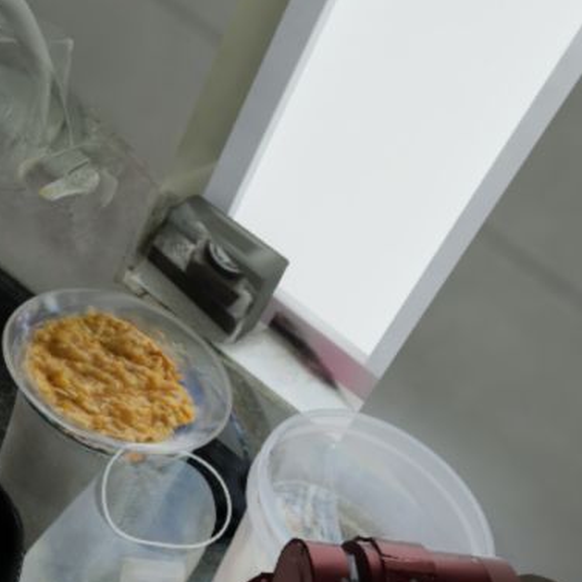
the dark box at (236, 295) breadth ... 144 mm
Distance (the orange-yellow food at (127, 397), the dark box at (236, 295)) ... 200 mm
